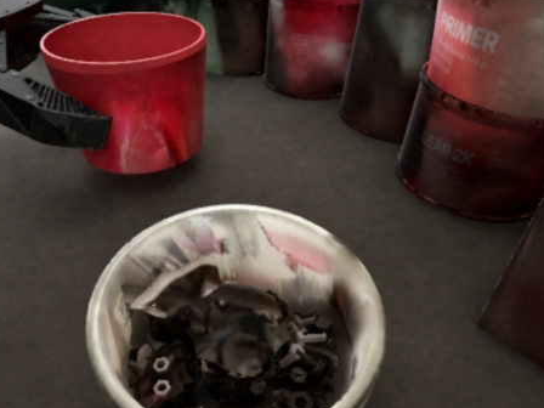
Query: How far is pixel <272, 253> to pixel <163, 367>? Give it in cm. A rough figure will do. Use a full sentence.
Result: The distance separating pixel <272, 253> and pixel <163, 367> is roughly 7 centimetres.
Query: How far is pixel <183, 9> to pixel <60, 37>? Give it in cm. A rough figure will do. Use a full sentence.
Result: The distance separating pixel <183, 9> and pixel <60, 37> is roughly 21 centimetres.
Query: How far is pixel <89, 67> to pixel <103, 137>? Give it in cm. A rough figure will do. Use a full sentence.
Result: The distance separating pixel <89, 67> and pixel <103, 137> is roughly 5 centimetres.
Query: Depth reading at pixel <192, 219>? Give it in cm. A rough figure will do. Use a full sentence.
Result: Along the camera's viewing axis, pixel <192, 219> is 20 centimetres out.
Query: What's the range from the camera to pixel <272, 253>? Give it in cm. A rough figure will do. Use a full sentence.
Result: Pixel <272, 253> sits 21 centimetres from the camera.
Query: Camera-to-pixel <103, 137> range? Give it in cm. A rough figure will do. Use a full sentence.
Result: The depth of pixel <103, 137> is 29 centimetres.
